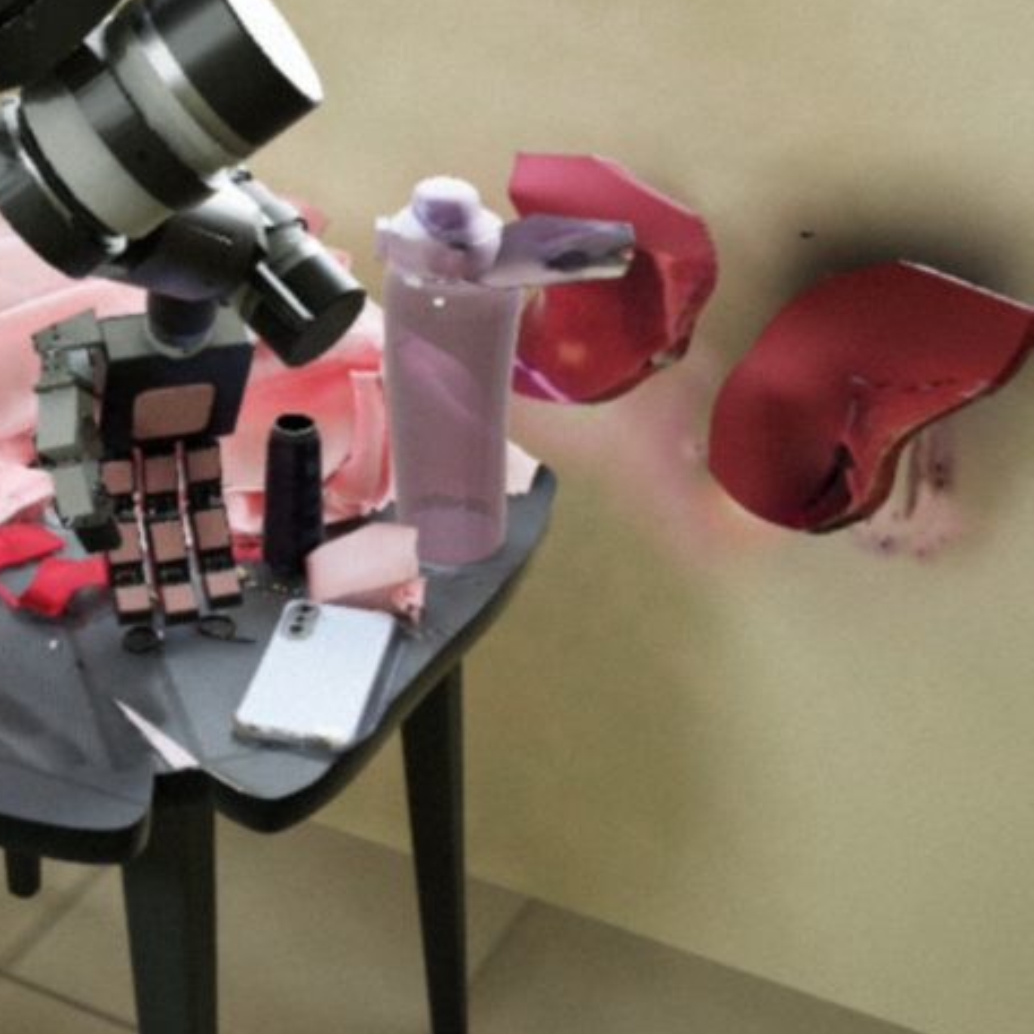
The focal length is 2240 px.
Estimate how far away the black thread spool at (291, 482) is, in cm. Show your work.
Actual size ≈ 13.5 cm
Edges: (291, 412), (291, 579)
Size in the image = 579 − 412 = 167 px
Depth = focal length × actual size / size in the image = 2240 × 13.5 / 167 = 181.1 cm
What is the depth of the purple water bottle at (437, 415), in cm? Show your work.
Actual size ≈ 9.9 cm
Edges: (384, 411), (508, 421)
Size in the image = √((508 − 384)² + (421 − 411)²) = 124 px
Depth = focal length × actual size / size in the image = 2240 × 9.9 / 124 = 178.8 cm
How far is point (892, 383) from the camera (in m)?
1.78
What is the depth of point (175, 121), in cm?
107.9
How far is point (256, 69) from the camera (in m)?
1.07
